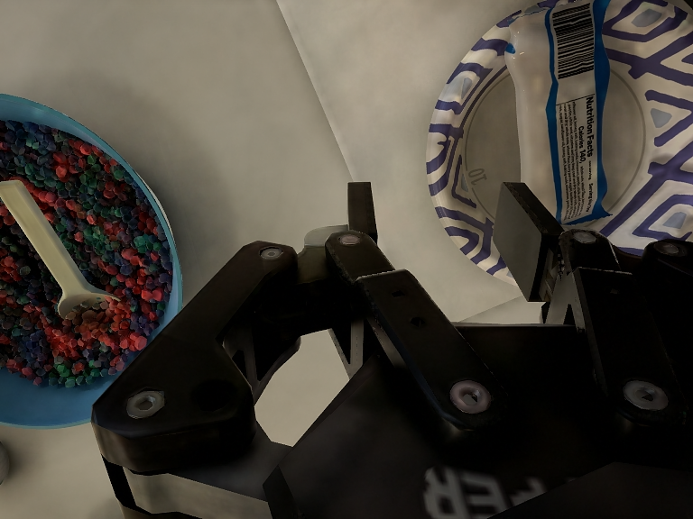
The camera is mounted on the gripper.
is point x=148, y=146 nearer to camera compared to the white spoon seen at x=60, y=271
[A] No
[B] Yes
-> A
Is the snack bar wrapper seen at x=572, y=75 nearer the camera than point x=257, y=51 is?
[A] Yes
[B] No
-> A
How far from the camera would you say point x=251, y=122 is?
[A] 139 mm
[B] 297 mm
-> B
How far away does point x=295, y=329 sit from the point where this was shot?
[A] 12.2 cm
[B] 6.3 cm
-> A
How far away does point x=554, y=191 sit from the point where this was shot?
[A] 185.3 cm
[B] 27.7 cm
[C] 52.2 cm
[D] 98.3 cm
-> B
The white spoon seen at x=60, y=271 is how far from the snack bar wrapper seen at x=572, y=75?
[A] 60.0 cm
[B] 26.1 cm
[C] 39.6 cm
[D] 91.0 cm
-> B
